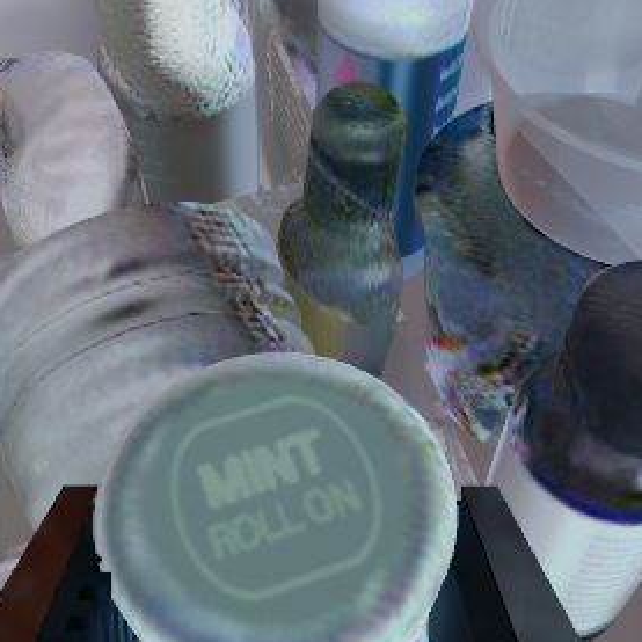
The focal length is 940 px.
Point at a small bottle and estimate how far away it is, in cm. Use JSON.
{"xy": [346, 281], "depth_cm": 15.2}
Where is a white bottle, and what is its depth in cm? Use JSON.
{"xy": [290, 619], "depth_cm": 7.6}
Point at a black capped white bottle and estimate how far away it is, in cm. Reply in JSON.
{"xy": [594, 434], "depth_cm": 11.9}
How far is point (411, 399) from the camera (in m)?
0.161
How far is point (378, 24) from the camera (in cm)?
16.1
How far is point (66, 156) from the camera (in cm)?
16.7
